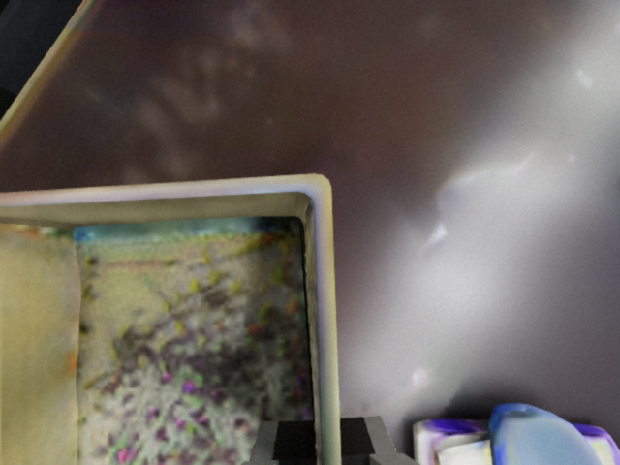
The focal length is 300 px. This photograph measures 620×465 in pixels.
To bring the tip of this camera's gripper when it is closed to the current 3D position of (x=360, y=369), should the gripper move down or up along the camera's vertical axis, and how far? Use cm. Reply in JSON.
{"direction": "down", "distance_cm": 4.0}

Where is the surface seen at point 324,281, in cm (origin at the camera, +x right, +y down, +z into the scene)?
(0.3, 0.9, 5.6)

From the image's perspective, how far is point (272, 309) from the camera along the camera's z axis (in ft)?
0.310

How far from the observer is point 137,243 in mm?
104

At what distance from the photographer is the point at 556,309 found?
0.208m

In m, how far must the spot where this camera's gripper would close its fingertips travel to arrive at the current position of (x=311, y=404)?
0.010

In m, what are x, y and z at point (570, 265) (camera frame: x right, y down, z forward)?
(0.181, 0.023, 0.208)

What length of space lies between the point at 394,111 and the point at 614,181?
160mm

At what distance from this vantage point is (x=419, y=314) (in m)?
0.214

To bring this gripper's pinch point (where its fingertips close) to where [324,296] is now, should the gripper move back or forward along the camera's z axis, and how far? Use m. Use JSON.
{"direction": "back", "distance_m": 0.028}

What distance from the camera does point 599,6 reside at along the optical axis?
213mm

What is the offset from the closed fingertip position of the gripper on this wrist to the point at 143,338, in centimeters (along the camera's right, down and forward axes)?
(-6.0, -2.3, 1.8)

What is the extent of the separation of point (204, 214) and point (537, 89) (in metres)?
0.250

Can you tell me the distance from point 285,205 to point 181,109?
0.660 feet

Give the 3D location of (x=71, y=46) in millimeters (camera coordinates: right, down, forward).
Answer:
(-191, -149, 239)

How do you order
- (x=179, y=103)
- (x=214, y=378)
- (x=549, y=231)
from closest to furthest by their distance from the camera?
(x=214, y=378) < (x=549, y=231) < (x=179, y=103)

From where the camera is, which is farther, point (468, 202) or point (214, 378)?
point (468, 202)

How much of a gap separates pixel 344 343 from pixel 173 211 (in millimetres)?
172

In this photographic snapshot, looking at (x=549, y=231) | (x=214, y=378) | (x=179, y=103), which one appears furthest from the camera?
(x=179, y=103)

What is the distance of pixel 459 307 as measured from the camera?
212 millimetres

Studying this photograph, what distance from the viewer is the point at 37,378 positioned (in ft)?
0.303

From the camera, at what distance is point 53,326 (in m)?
0.098

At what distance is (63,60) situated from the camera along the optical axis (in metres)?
0.239

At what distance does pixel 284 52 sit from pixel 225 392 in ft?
0.754

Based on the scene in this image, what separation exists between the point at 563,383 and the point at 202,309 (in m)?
0.249

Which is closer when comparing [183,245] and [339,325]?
[183,245]

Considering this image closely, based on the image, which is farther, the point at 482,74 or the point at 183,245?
the point at 482,74
